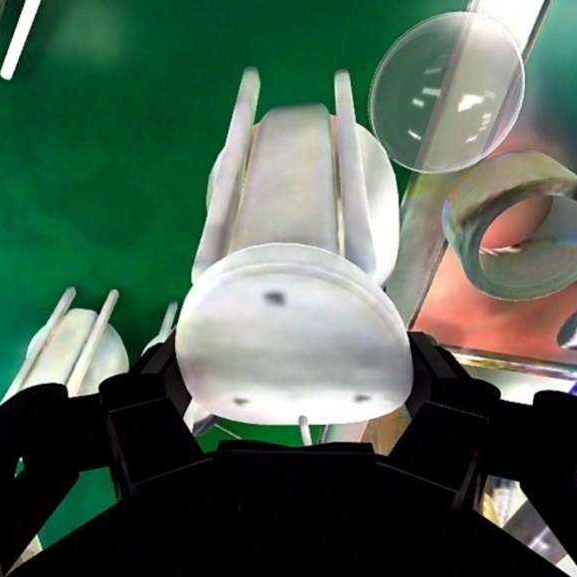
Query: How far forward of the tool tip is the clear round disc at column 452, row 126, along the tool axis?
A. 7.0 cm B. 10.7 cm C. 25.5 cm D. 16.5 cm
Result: D. 16.5 cm
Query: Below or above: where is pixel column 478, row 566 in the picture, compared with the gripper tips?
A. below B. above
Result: A. below
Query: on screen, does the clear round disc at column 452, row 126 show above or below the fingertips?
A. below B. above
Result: B. above
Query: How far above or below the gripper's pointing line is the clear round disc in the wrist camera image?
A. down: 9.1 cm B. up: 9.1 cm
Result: B. up: 9.1 cm
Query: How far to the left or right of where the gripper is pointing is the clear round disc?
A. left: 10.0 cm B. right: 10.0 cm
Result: B. right: 10.0 cm
